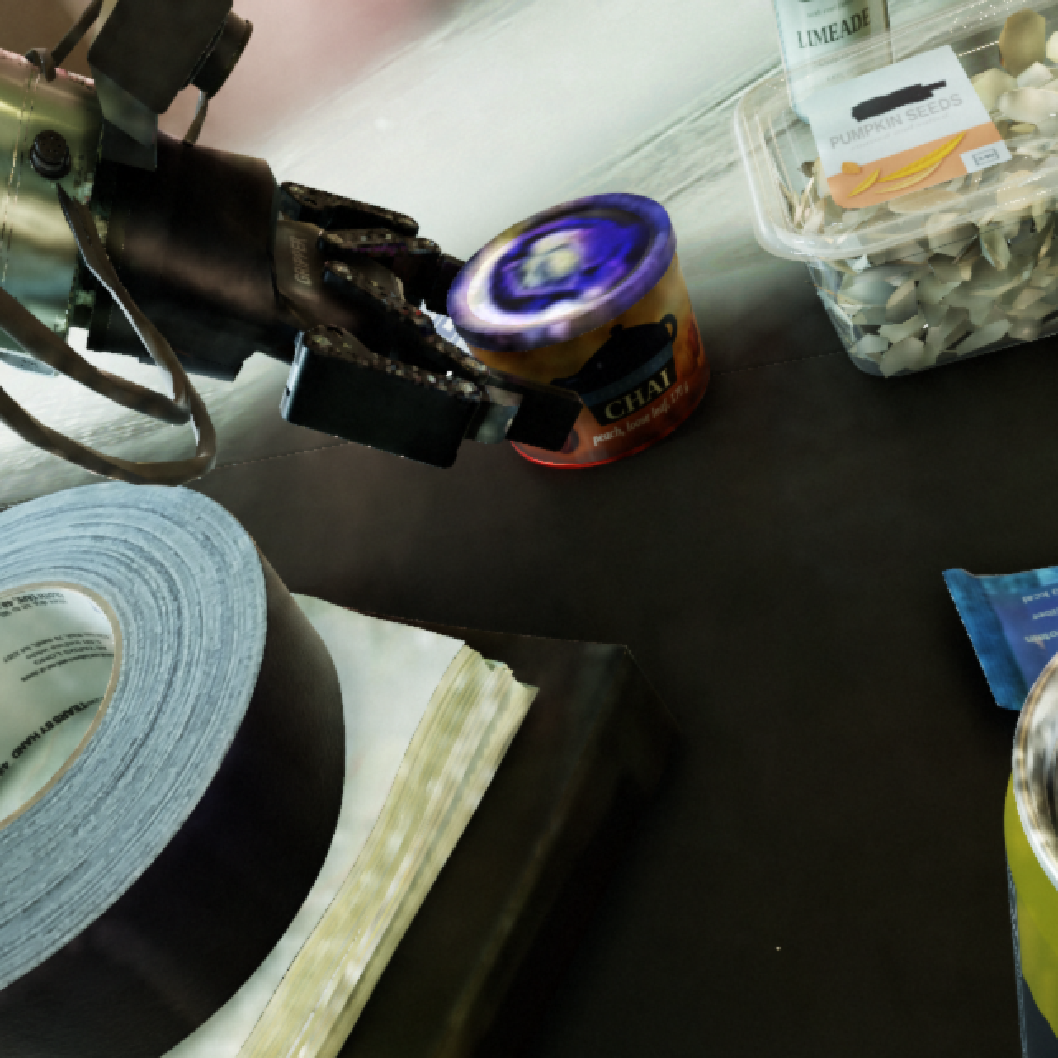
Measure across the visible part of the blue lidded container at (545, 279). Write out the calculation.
True span ≈ 8.5 cm
Endpoints: (453, 326), (669, 218)
Span in pixels = √((669 − 453)² + (326 − 218)²) = 241 px
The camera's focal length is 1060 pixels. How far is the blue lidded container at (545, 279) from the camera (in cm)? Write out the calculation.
Depth = focal length × true span / span in pixels = 1060 × 8.5 / 241 = 37.4 cm
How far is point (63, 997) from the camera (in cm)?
20.2
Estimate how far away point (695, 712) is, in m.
0.314
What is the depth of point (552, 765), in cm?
27.4
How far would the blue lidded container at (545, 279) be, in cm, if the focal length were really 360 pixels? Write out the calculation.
Depth = focal length × true span / span in pixels = 360 × 8.5 / 241 = 12.7 cm
